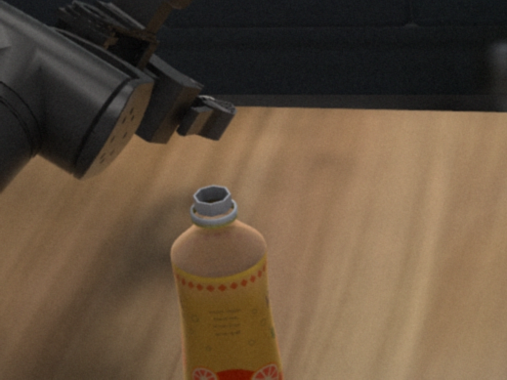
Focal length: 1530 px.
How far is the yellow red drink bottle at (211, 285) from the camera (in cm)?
105.9
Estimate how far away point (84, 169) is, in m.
0.997
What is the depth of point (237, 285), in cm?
103.5
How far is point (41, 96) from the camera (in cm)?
98.4
